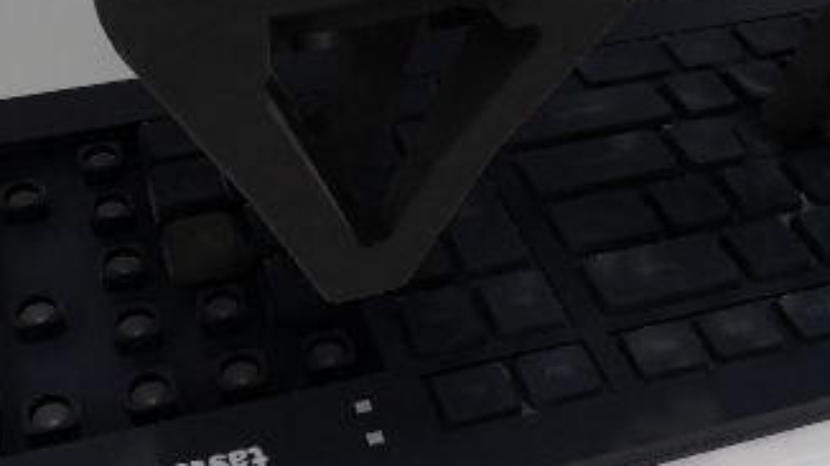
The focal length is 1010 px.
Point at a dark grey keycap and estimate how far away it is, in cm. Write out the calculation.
Pixel: (197, 238)
Edges: (165, 255), (241, 239)
Size in the image = √((241 - 165)² + (255 - 239)²) = 78 px
Physical size ≈ 1.7 cm
Depth = focal length × physical size / size in the image = 1010 × 1.7 / 78 = 22.0 cm
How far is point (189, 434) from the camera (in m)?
0.198
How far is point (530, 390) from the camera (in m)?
0.205
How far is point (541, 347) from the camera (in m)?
0.214
